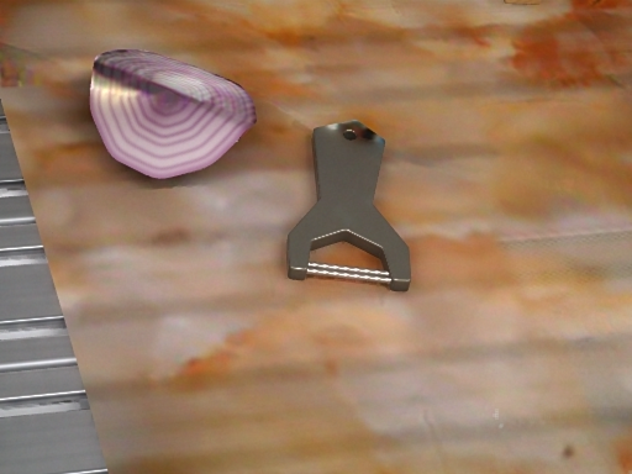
Q: Next, the distance between the spot at pixel (348, 168) and the metal peeler near (343, 194).
A: It's about 0.017 metres.
Q: How far does the spot at pixel (193, 38) sit from the spot at pixel (507, 137)?
A: Estimated: 0.157 metres.
Q: Pick the nearer of the spot at pixel (153, 437) and the spot at pixel (193, 38).
A: Looks like the spot at pixel (153, 437).
